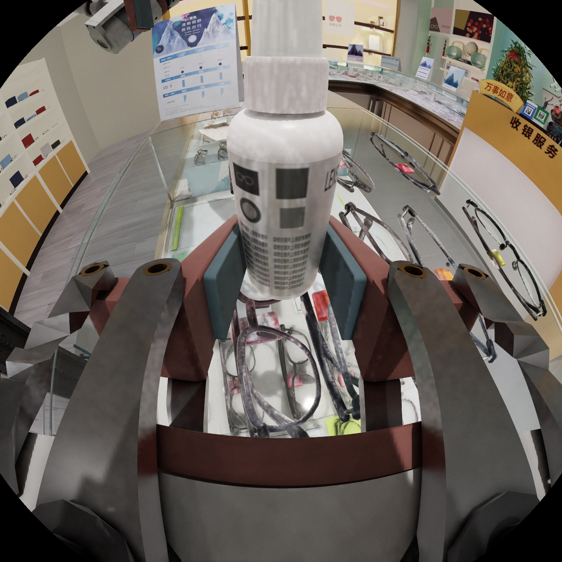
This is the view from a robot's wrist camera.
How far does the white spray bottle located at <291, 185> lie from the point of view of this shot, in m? 0.054
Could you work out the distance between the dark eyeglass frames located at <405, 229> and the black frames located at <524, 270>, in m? 0.144
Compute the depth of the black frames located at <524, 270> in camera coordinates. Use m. 0.142
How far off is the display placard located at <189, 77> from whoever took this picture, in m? 0.370
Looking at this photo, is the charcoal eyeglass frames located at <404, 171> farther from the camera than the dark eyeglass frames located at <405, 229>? yes
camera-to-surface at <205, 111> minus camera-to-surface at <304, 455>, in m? 0.419
